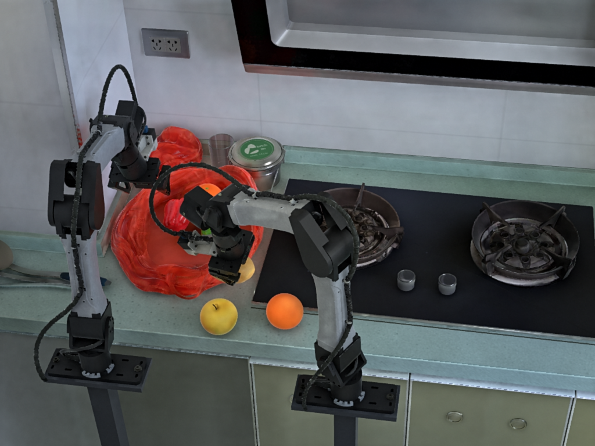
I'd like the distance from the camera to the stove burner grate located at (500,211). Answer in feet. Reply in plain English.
Seen from the camera, the stove burner grate located at (500,211) lies at a depth of 8.1 ft.

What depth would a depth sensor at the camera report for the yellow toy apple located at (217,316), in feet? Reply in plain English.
The distance from the camera to the yellow toy apple located at (217,316) is 7.2 ft.

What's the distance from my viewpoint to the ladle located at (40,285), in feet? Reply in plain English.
Along the camera's viewing axis, the ladle located at (40,285) is 7.8 ft out.

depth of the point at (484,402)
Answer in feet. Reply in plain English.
The estimated depth of the point at (484,402) from the camera is 7.4 ft.

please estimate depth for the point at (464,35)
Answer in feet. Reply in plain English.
In camera coordinates, the point at (464,35) has a depth of 7.6 ft.

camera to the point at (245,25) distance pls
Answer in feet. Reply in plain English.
From where the picture was taken, the point at (245,25) is about 7.6 ft away.

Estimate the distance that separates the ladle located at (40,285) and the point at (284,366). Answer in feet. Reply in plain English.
The straight-line distance between the ladle located at (40,285) and the point at (284,366) is 1.9 ft.

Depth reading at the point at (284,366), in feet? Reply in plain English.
The point at (284,366) sits 7.4 ft from the camera.

